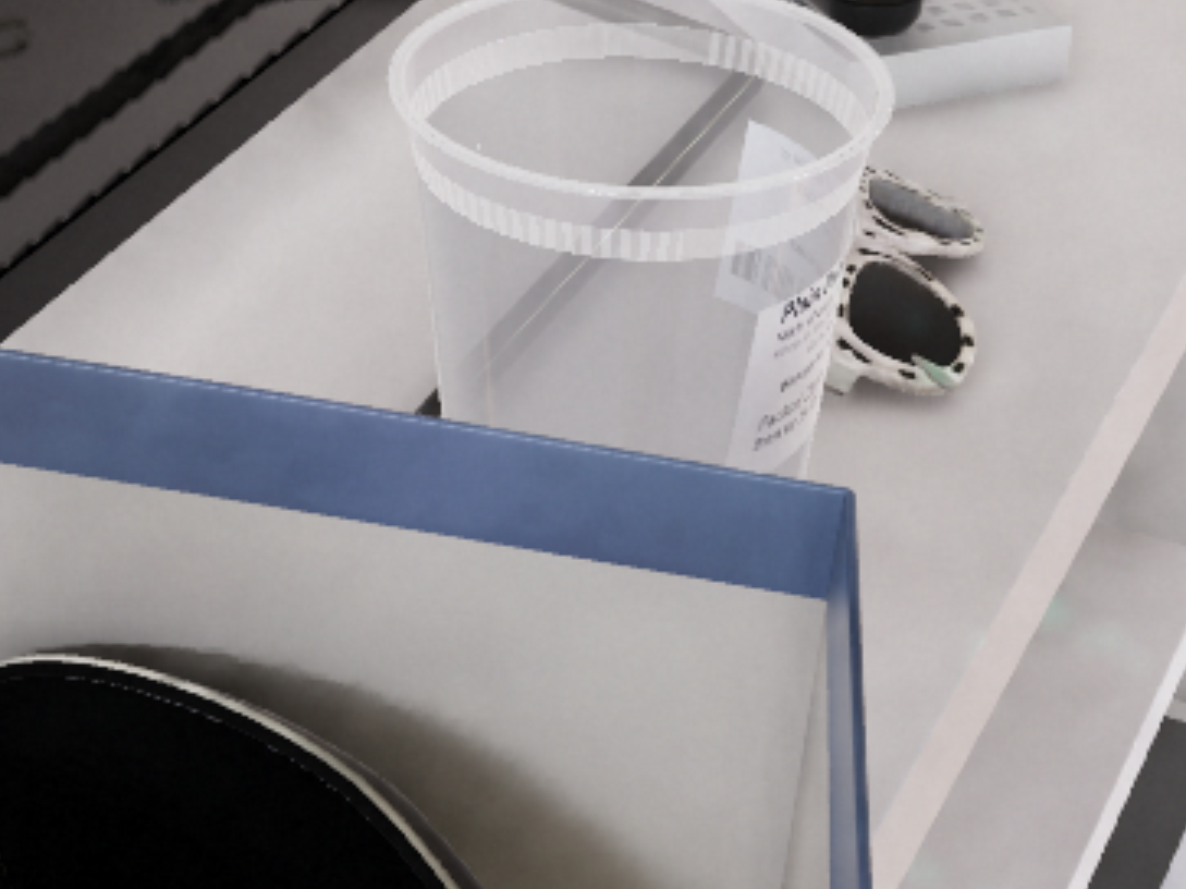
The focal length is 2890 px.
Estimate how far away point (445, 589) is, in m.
0.520
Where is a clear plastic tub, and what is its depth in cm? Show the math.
Position in the image: (687, 335)
Edges: (415, 173), (849, 247)
Size in pixels = √((849 − 415)² + (247 − 173)²) = 440 px
Real size ≈ 9.9 cm
Distance = focal length × real size / size in pixels = 2890 × 9.9 / 440 = 65.0 cm
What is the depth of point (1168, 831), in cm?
111.7
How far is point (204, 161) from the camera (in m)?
0.835
